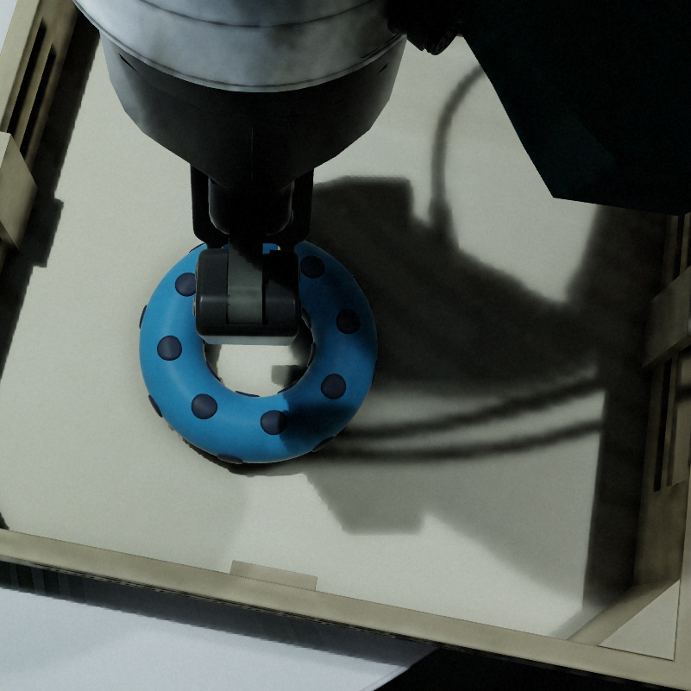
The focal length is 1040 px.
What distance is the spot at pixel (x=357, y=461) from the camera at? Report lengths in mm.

428 mm.

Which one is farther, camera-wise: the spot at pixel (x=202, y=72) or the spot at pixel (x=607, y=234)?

The spot at pixel (x=607, y=234).

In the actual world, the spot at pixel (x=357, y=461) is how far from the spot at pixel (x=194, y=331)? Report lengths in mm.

85 mm.

